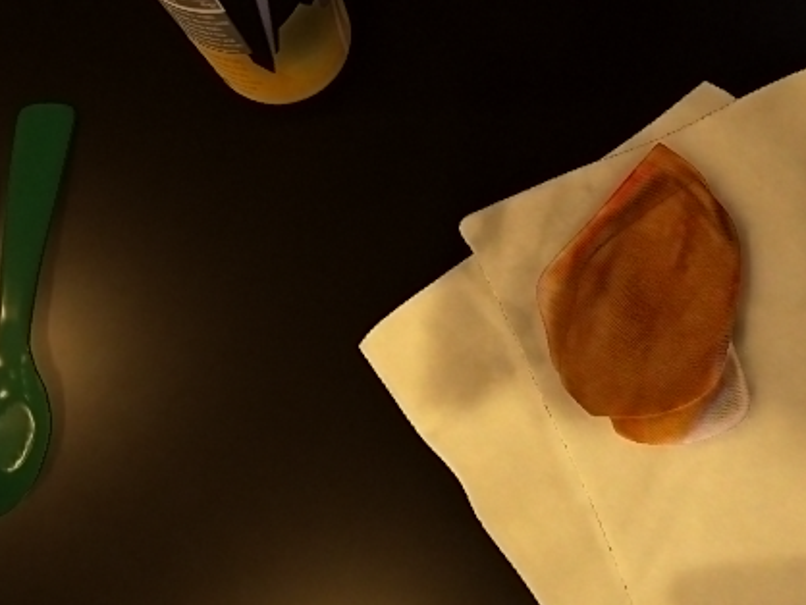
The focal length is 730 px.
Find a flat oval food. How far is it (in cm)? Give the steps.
Pixel: (658, 367)
Opposite edges: (632, 173), (649, 444)
Apparent size = sqrt((649 - 632)^2 + (444 - 173)^2) = 272 px
Actual size: about 9.6 cm
Distance from the camera = focal length * actual size / apparent size = 730 * 9.6 / 272 = 25.8 cm
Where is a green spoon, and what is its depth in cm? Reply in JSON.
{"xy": [22, 413], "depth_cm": 26.8}
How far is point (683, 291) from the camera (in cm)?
25.4
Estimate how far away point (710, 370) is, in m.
0.25
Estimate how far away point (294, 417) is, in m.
0.26
